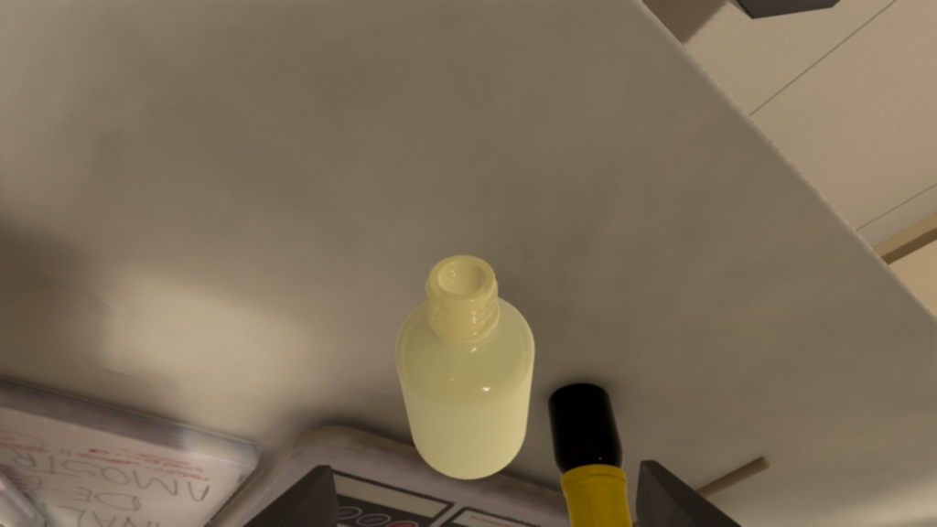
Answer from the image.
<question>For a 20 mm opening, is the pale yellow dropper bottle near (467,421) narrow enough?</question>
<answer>no</answer>
